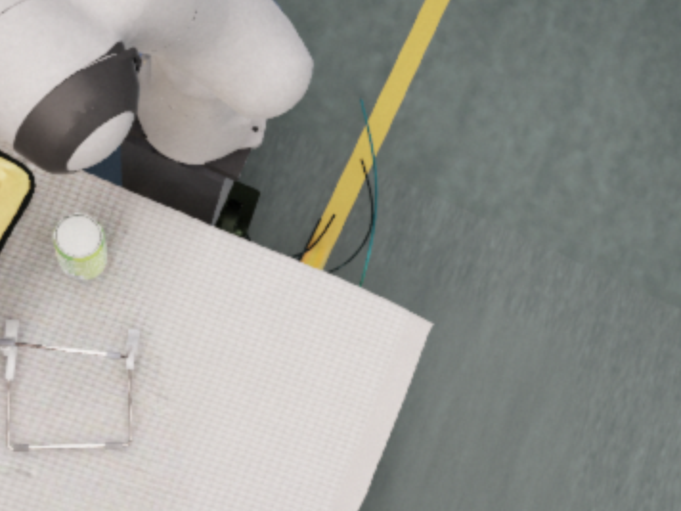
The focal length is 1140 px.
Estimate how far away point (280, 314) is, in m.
1.506
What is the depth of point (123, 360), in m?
1.436
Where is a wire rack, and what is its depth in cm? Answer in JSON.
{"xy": [10, 335], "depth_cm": 138.7}
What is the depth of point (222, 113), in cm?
136.0
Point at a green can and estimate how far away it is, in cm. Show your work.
Pixel: (71, 242)
Endpoints: (55, 252), (104, 240)
Size in the image = sqrt((104 - 55)^2 + (252 - 240)^2) = 50 px
Real size ≈ 5.6 cm
Depth = focal length * real size / size in the image = 1140 * 5.6 / 50 = 127.7 cm
